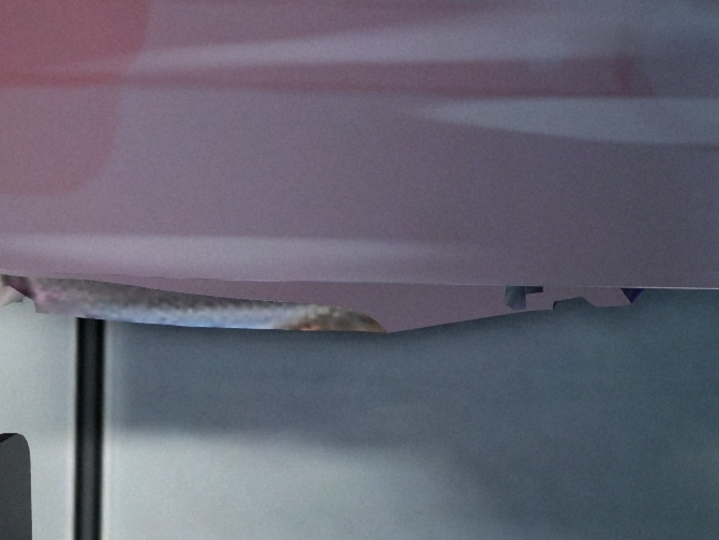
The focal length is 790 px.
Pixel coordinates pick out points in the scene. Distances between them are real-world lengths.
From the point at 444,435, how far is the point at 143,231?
7.2 centimetres

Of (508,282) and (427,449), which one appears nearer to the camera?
(508,282)

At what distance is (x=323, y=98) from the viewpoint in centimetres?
12.9

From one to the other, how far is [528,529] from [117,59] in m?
0.118

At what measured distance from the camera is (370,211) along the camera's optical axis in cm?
12.8

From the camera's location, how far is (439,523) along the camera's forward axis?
0.160 meters

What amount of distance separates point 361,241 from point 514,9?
4.6 centimetres

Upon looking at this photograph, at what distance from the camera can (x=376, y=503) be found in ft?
0.527

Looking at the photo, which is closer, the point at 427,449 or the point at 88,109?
the point at 88,109

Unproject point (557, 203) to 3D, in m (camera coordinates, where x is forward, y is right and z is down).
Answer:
(0.127, 0.032, -0.011)

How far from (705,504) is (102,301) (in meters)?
0.127

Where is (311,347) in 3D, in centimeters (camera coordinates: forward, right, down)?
(16.1, -1.0, 1.6)

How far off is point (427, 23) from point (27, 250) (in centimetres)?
7.5

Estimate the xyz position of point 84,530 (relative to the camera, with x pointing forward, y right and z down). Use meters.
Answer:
(0.163, -0.056, 0.053)

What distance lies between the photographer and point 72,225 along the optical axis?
0.426ft

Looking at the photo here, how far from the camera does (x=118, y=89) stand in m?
0.131

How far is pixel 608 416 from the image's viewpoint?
159 millimetres

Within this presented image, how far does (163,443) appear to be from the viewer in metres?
0.163

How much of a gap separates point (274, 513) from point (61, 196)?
7.6 centimetres

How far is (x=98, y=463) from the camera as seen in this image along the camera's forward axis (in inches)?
6.43

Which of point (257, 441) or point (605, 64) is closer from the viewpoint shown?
point (605, 64)
